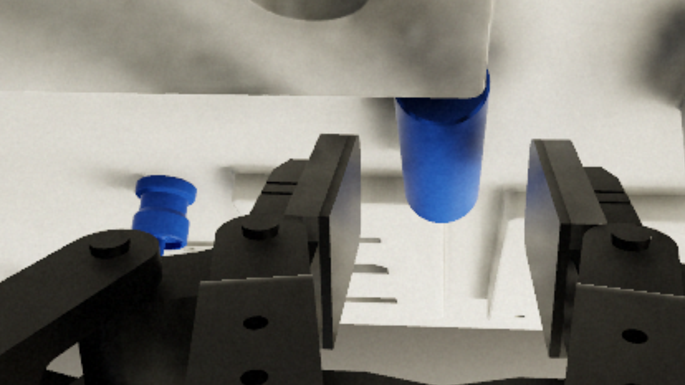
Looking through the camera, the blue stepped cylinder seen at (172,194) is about 215mm away.
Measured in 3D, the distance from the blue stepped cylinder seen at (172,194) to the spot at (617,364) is 152mm.
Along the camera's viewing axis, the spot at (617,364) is 78mm out.
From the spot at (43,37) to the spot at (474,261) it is 168mm.
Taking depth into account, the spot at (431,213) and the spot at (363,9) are 73mm apart.
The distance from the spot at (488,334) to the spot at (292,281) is 320mm.
